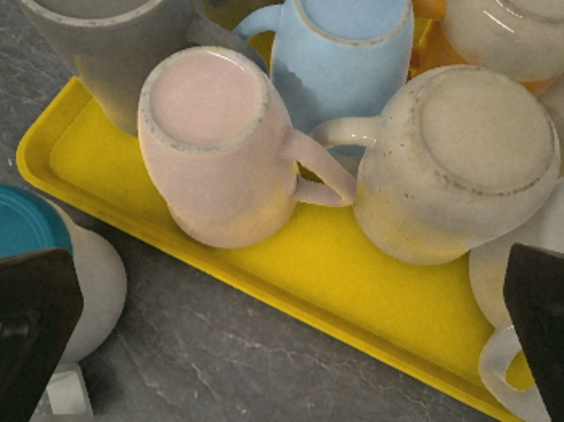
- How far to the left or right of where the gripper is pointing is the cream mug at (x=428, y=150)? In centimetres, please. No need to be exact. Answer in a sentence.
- That's 6 centimetres to the right.
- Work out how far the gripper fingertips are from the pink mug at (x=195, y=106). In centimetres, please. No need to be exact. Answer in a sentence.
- It measures 11 centimetres.
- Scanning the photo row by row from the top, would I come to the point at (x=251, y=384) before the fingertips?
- No.
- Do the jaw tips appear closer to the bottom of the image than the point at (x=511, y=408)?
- No.
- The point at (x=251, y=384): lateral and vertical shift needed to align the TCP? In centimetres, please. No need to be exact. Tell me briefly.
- Approximately 3 centimetres to the left and 14 centimetres down.
